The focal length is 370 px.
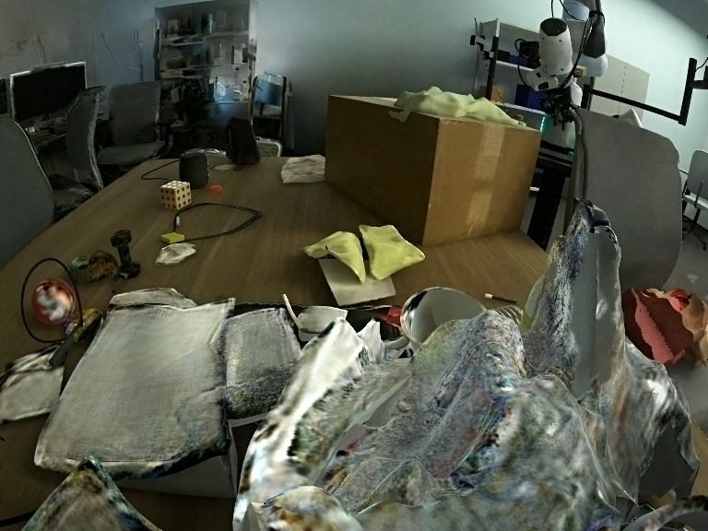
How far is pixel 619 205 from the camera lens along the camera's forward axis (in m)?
0.74

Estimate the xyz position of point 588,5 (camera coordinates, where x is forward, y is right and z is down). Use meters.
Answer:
(0.683, 0.648, -0.719)

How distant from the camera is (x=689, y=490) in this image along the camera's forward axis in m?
0.20

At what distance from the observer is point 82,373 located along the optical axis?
330mm

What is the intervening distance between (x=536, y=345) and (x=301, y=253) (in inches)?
17.96

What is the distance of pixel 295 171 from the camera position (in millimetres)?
1097

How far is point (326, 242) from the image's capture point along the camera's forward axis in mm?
657

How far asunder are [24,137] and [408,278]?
4.099ft

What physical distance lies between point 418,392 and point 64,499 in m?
0.29

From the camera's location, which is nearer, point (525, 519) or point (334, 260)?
point (525, 519)

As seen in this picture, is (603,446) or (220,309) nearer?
(603,446)

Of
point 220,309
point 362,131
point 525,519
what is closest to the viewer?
point 525,519

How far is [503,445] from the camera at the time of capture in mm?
186

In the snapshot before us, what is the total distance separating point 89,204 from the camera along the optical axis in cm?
83.8

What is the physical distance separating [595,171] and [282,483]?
2.847 ft

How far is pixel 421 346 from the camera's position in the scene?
325 mm

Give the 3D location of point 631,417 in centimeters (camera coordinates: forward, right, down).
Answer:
(22.6, 23.1, 12.6)

